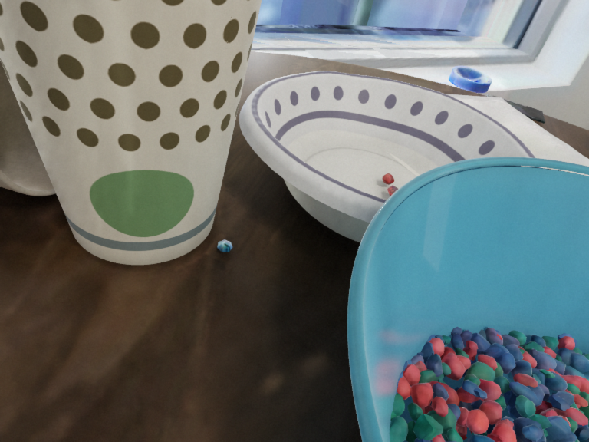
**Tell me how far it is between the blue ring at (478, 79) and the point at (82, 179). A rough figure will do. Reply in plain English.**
~107 centimetres

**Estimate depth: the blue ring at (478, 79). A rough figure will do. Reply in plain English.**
100 centimetres from the camera.

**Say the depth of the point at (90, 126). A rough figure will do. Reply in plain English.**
Looks like 11 centimetres.

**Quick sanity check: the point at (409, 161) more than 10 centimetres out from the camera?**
Yes.

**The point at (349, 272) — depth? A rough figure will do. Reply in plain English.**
18 centimetres, roughly.

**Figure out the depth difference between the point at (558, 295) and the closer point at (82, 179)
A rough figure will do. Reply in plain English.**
The point at (558, 295) is 3 centimetres farther back.

